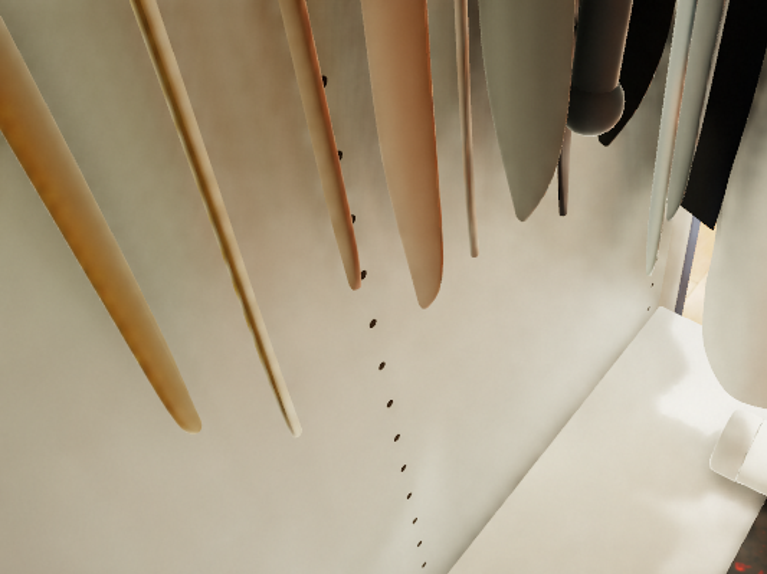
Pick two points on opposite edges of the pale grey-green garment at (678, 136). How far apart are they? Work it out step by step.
Physical span ≈ 2.4 cm
Edge pixels: (659, 132), (696, 140)
Span in pixels = √((696 - 659)² + (140 - 132)²) = 38 px
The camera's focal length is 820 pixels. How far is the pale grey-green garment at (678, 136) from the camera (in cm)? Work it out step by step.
Depth = focal length × physical span / span in pixels = 820 × 2.4 / 38 = 51.8 cm
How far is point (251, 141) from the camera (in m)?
0.266
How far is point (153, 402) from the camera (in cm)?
28.1
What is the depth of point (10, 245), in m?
0.214
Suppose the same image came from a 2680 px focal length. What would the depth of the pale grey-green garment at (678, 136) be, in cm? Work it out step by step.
Depth = focal length × physical span / span in pixels = 2680 × 2.4 / 38 = 169.3 cm
